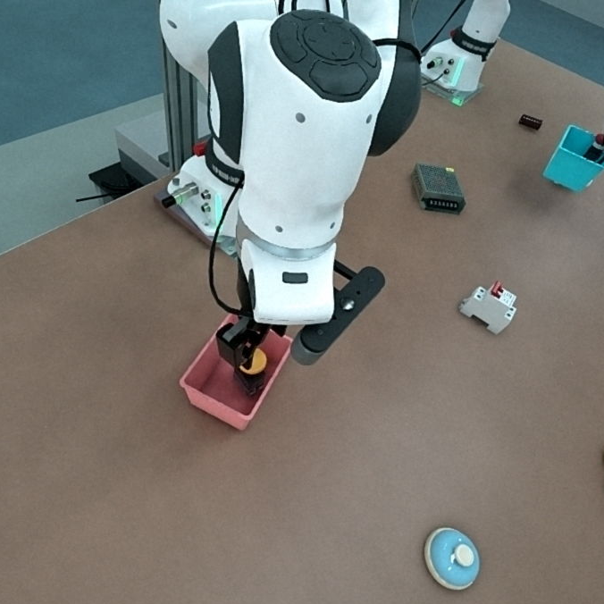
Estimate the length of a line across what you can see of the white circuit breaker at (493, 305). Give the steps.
Real size ≈ 8.1 cm
Endpoints: (473, 292), (511, 317)
Apparent size = sqrt((511 - 473)^2 + (317 - 292)^2) = 45 px
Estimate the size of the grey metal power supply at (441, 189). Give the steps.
Real size ≈ 11.8 cm
Endpoints: (412, 185), (462, 192)
Apparent size = sqrt((462 - 412)^2 + (192 - 185)^2) = 50 px
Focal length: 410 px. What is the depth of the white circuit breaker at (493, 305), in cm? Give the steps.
Distance = focal length * real size / apparent size = 410 * 8.1 / 45 = 73.8 cm
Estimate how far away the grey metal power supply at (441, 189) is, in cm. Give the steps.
Distance = focal length * real size / apparent size = 410 * 11.8 / 50 = 96.8 cm
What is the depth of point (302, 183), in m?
0.266
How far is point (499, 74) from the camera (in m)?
1.543
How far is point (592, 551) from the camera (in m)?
0.577
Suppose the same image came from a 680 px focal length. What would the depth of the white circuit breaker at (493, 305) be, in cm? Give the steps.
Distance = focal length * real size / apparent size = 680 * 8.1 / 45 = 122.4 cm
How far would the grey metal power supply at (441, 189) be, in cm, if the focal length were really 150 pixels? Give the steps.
Distance = focal length * real size / apparent size = 150 * 11.8 / 50 = 35.4 cm
